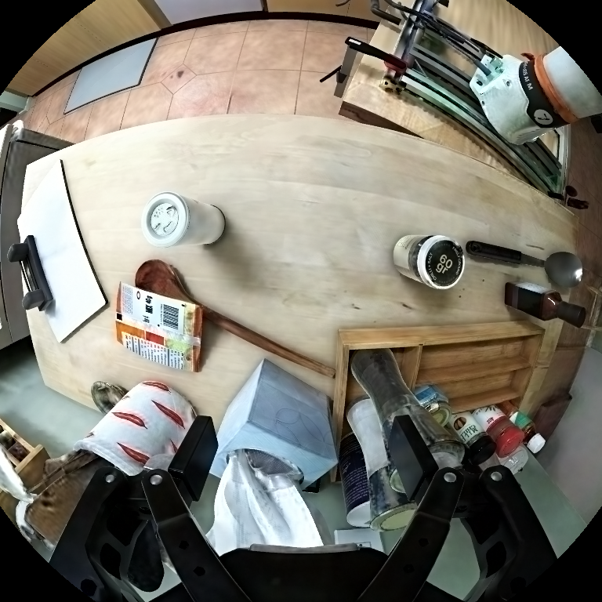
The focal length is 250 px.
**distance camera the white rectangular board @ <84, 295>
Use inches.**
Around 12.1 inches.

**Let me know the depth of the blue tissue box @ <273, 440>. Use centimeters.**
Maybe 21.6 centimeters.

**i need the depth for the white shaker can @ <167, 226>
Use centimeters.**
Somewhere near 18.9 centimeters.

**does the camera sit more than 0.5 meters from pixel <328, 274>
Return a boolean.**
false

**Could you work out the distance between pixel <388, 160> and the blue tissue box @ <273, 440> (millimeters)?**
That's roughly 347 millimeters.

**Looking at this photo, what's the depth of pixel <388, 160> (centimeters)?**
Roughly 27.2 centimeters from the viewpoint.

